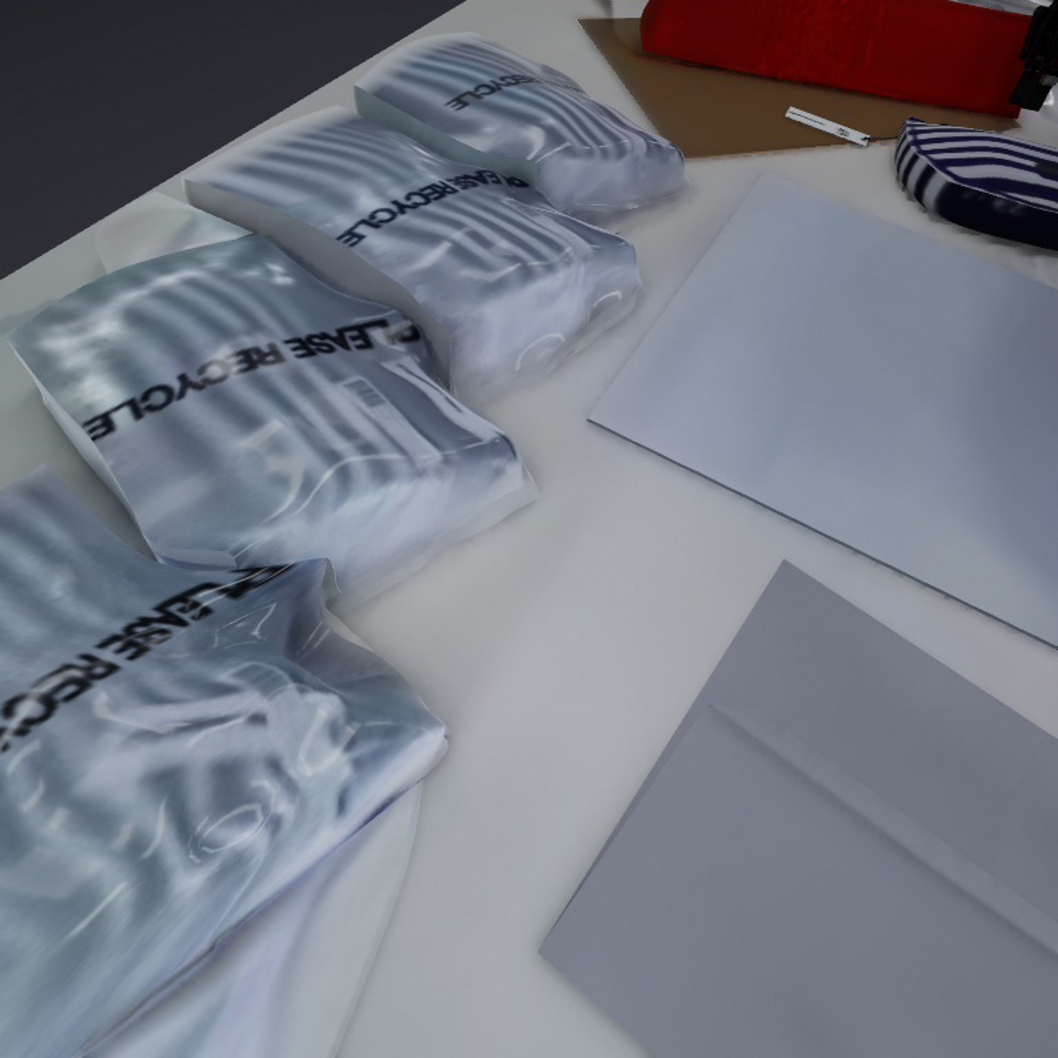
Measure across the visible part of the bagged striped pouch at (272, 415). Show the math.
Actual size ≈ 26.4 cm
Endpoints: (132, 516), (409, 319)
Size in the image = √((409 − 132)² + (516 − 319)²) = 340 px
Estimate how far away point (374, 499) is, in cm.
48.1
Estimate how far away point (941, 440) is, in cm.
65.4
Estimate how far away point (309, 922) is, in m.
0.40
